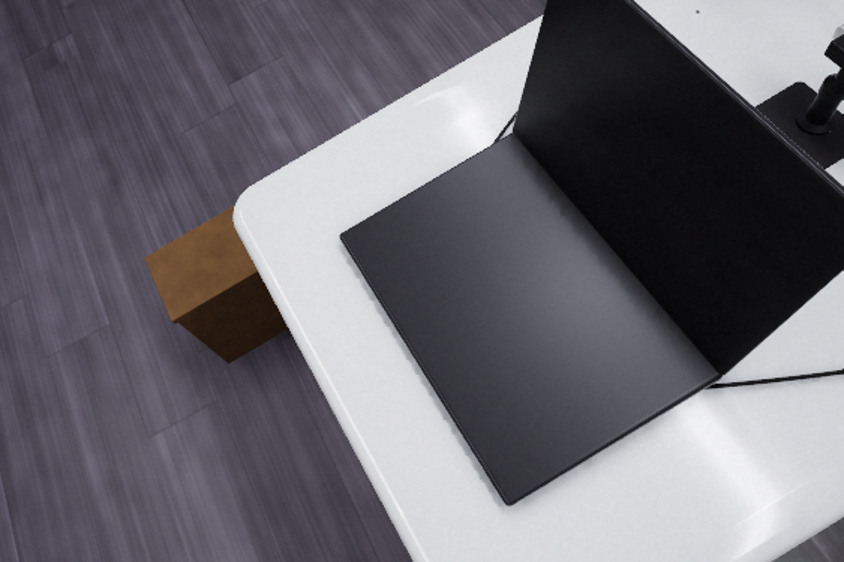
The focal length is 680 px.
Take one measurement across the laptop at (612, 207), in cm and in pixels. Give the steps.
True size ≈ 40.4 cm
Edge pixels: (440, 402), (725, 81)
Apparent size = √((725 − 440)² + (402 − 81)²) = 429 px
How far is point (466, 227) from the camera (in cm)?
82.1
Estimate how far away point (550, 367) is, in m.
0.73
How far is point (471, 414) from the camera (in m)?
0.73
